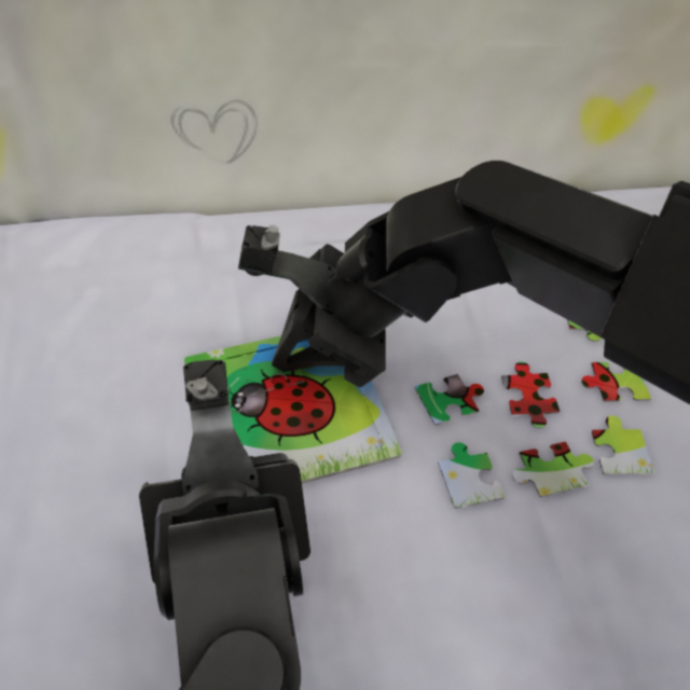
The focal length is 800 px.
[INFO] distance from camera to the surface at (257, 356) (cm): 69.9
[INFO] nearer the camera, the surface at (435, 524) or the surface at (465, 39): surface at (435, 524)
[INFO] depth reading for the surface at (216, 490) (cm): 46.6
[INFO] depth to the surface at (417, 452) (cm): 64.7
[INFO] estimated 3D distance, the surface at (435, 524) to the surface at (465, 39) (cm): 42.3
